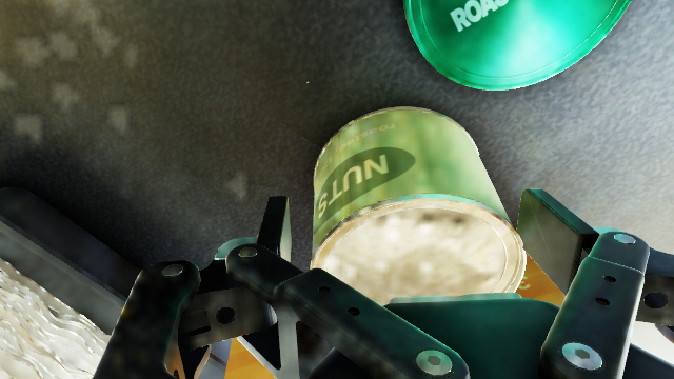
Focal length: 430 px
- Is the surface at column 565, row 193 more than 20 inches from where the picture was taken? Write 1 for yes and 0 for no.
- 0
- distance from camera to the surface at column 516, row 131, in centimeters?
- Close to 20.4 centimeters.
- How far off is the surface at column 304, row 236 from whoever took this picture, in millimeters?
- Maybe 246 millimeters.
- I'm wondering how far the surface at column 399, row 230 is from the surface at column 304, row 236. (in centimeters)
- That's roughly 9.9 centimeters.
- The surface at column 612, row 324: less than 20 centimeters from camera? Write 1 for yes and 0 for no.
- 1
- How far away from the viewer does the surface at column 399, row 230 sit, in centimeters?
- Approximately 15.8 centimeters.
